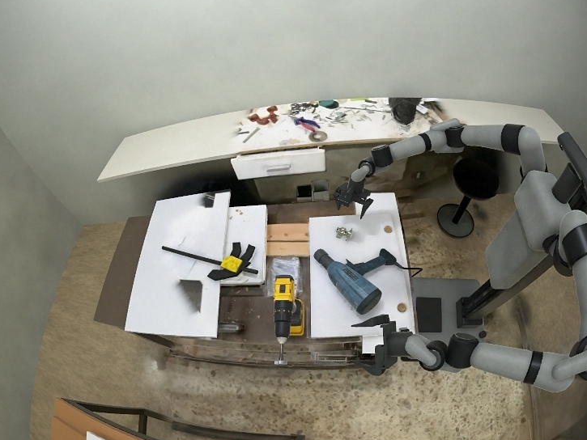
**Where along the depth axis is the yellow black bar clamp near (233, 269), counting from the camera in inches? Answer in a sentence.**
The yellow black bar clamp near (233, 269) sits about 35.4 in away.

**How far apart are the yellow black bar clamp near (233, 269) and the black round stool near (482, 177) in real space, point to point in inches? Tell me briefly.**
About 59.9 in.

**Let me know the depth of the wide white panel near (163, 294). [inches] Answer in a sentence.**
It's roughly 35.2 in from the lens.

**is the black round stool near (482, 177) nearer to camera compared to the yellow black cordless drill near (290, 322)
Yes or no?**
no

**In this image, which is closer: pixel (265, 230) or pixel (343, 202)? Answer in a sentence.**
It looks like pixel (343, 202) is nearer.

